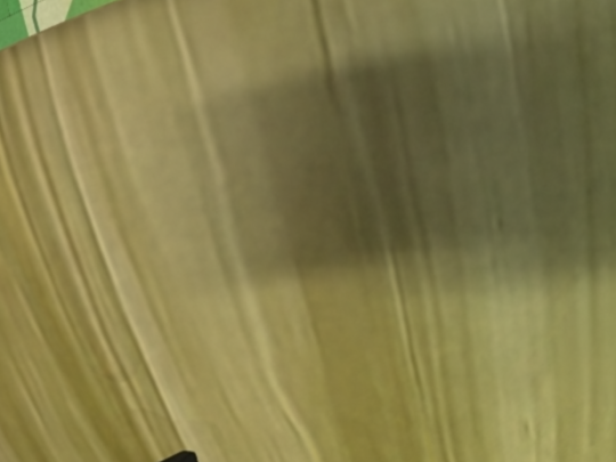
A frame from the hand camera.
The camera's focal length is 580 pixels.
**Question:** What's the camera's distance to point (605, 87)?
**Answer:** Maybe 17.4 cm.

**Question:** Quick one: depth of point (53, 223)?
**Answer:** It's about 23.5 cm away.

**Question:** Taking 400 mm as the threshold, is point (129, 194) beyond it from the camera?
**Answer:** No.

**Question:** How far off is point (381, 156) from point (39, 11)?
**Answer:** Straight line: 14.3 cm.

